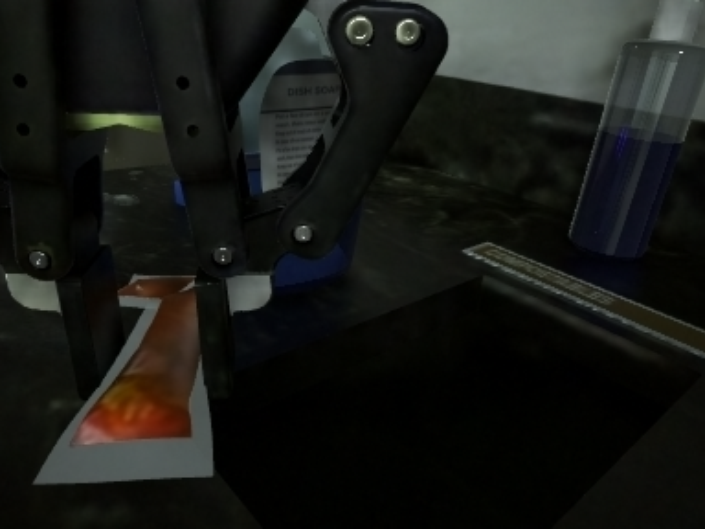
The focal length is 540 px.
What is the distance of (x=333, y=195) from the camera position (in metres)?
0.121

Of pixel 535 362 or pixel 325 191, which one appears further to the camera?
pixel 535 362

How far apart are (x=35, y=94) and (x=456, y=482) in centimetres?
49.8

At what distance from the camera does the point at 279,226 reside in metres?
0.123

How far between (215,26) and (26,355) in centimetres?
20.6

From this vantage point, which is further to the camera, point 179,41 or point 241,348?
point 241,348

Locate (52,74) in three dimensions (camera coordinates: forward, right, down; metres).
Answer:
(0.101, -0.057, -0.036)

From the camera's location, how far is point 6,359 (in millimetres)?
241

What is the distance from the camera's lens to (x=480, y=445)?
0.480 metres

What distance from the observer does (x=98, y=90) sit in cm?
10.9

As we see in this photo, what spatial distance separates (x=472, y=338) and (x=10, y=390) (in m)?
0.342

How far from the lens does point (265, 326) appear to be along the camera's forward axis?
288 millimetres

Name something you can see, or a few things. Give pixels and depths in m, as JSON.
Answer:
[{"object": "packet", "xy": [142, 412], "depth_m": 0.129}, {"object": "clear bottle", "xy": [641, 127], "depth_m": 0.379}]

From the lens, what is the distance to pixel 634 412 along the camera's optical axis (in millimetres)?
374

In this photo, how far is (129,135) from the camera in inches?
37.63

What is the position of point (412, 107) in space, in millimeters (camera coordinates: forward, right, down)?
(114, 12, -33)

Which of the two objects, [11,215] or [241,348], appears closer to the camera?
[11,215]

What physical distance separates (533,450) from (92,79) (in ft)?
1.409
